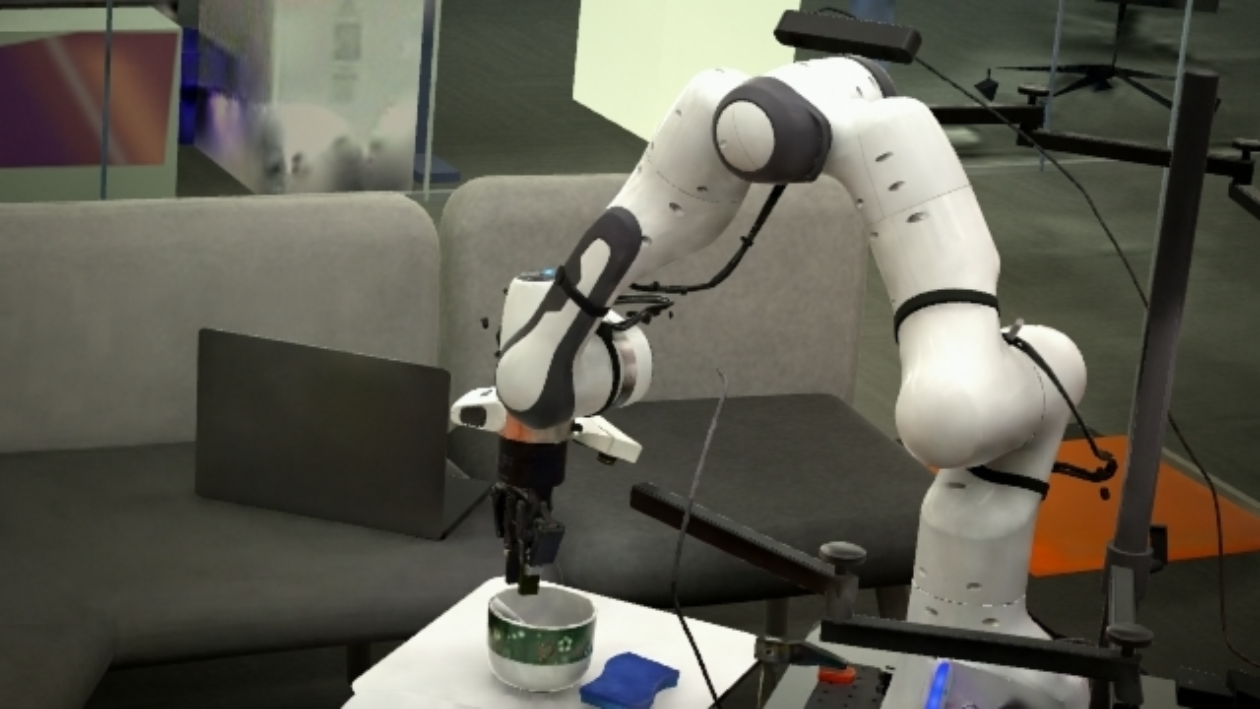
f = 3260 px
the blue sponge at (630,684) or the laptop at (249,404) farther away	The laptop
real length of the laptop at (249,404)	0.36 metres
